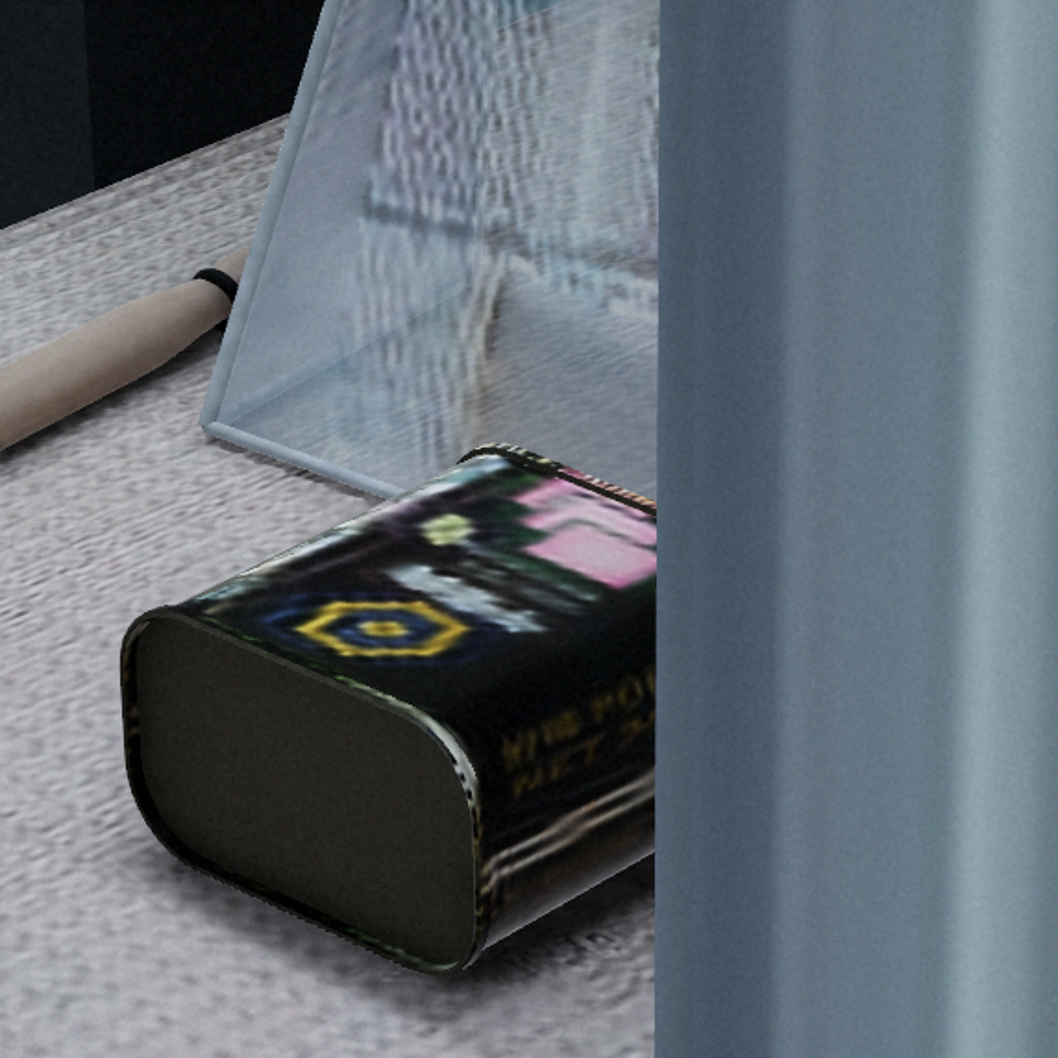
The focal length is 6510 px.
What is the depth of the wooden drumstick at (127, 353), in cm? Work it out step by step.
Physical size ≈ 1.5 cm
Endpoints: (106, 312), (140, 377)
Size in the image = √((140 − 106)² + (377 − 312)²) = 73 px
Distance = focal length × physical size ÷ size in the image = 6510 × 1.5 ÷ 73 = 133.8 cm
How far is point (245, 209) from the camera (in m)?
1.419
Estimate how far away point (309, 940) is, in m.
1.148
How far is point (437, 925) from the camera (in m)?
1.133
